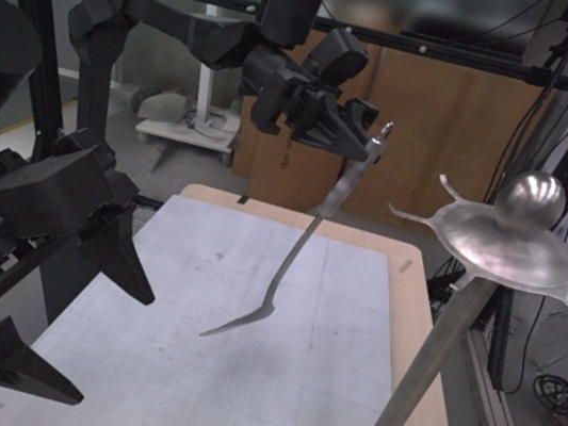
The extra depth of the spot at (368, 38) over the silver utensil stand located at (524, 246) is 110.5cm.
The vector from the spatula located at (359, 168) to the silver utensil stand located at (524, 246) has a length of 21.1cm.
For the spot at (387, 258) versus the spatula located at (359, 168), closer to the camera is the spatula located at (359, 168).
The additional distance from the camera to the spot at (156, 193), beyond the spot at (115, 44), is 150.5cm.
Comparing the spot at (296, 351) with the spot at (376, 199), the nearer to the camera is the spot at (296, 351).
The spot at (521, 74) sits 129.9cm from the camera.
